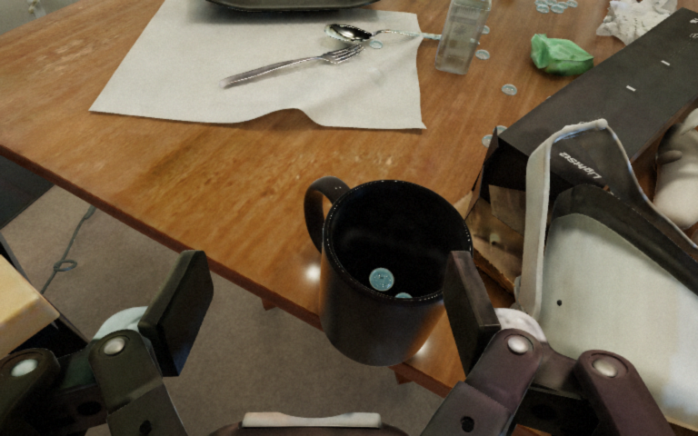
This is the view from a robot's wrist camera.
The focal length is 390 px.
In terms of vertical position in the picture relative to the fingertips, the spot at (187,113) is further up.
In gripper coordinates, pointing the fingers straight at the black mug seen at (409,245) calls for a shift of 5.0 cm right and 6.8 cm down.
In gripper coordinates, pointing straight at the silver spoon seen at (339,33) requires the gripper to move up.
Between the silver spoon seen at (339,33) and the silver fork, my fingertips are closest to the silver fork.
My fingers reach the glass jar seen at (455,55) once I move 13.7 cm right, 1.2 cm up and 37.8 cm forward.
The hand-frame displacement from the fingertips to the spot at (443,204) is 6.3 cm right, 2.1 cm down and 7.3 cm forward.
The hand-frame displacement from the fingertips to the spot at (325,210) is 1.2 cm left, 8.0 cm down and 16.8 cm forward.
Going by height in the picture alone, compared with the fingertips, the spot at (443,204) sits higher.
